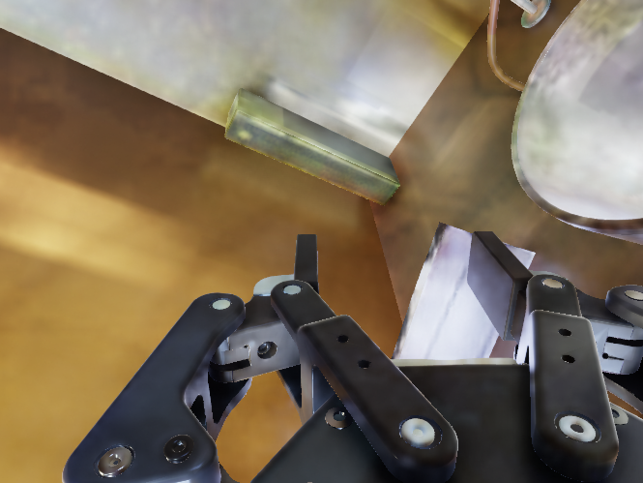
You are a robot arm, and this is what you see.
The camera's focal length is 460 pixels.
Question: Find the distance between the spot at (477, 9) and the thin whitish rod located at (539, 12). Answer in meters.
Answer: 0.059

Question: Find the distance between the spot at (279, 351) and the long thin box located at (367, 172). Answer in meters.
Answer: 0.216

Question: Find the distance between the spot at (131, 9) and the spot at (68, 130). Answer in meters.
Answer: 0.094

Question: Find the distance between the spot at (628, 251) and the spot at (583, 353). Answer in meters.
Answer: 0.096

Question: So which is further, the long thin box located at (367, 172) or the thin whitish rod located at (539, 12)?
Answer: long thin box

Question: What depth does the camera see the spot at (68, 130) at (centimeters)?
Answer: 24.8

